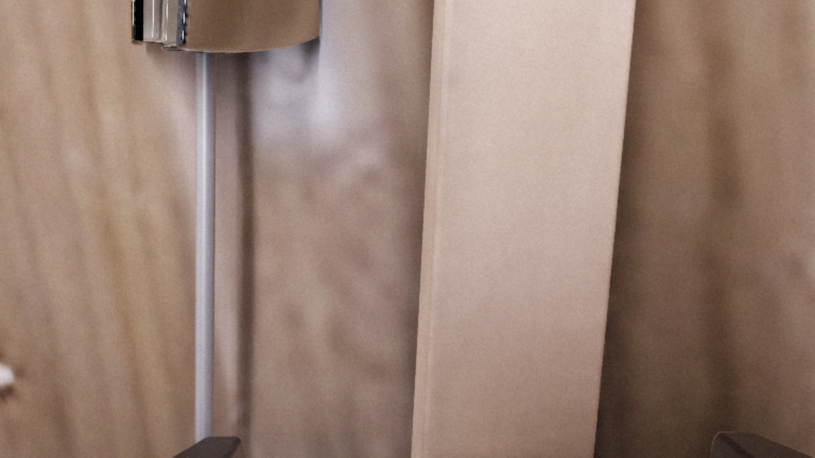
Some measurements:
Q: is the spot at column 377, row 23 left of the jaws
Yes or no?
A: yes
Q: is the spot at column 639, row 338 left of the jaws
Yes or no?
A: no
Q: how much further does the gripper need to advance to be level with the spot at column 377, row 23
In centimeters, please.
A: approx. 5.8 centimeters
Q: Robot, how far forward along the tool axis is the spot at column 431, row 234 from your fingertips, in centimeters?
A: approx. 3.8 centimeters
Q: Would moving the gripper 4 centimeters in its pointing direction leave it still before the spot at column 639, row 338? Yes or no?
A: yes
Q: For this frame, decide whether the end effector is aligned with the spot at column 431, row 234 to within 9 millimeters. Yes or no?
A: no
